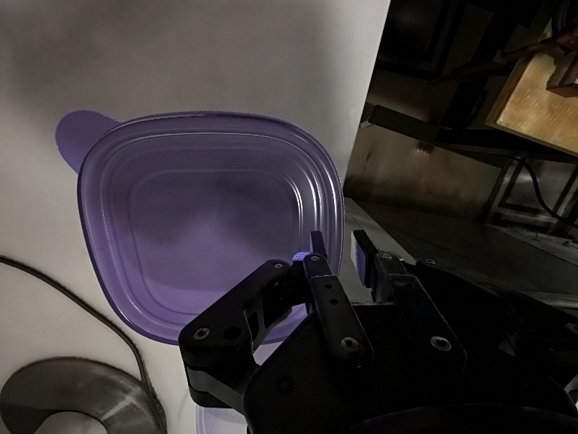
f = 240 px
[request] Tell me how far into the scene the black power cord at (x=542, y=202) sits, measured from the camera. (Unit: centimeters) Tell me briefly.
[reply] The camera is separated from the black power cord at (x=542, y=202) by 64.1 centimeters.
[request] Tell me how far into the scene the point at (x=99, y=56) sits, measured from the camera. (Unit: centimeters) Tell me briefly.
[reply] The camera is separated from the point at (x=99, y=56) by 18.6 centimeters.
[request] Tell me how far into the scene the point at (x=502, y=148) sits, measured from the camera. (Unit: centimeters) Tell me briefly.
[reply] The camera is separated from the point at (x=502, y=148) by 65.9 centimeters.
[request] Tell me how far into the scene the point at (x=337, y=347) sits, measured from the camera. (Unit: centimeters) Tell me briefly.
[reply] The camera is separated from the point at (x=337, y=347) by 6.7 centimeters.
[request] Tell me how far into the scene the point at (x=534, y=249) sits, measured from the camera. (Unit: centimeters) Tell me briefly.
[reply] The camera is separated from the point at (x=534, y=249) by 82.1 centimeters.
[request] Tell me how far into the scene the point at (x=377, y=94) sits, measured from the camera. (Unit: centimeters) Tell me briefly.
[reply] The camera is separated from the point at (x=377, y=94) by 102.7 centimeters.
